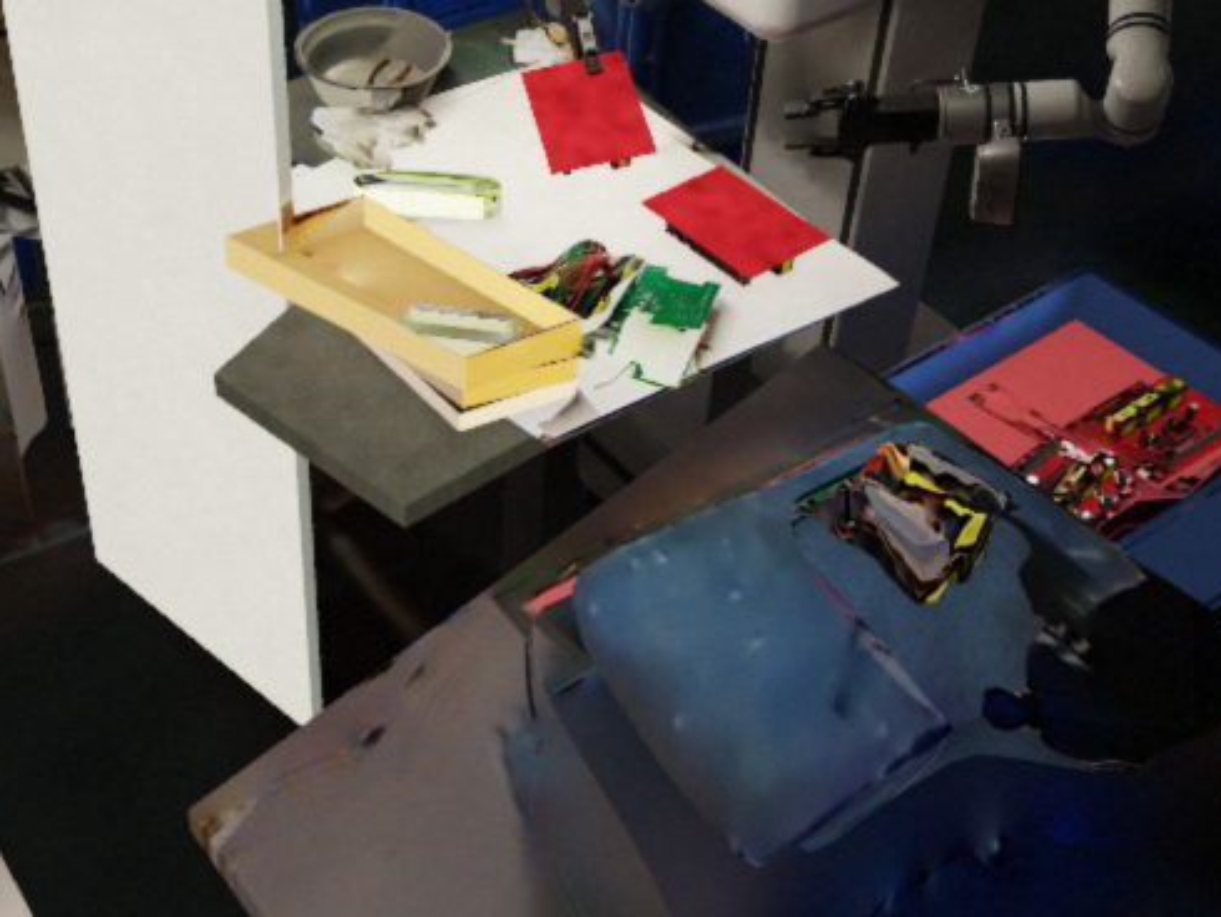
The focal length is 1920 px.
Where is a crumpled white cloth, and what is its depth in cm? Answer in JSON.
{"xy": [362, 135], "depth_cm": 233.5}
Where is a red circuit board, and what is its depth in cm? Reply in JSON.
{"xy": [611, 105], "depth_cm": 225.3}
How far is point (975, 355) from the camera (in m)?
2.42
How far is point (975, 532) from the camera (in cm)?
179.7
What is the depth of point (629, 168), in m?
2.31
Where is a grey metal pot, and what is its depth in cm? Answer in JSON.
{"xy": [342, 48], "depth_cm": 247.5}
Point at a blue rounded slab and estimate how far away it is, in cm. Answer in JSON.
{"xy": [716, 631], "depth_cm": 180.7}
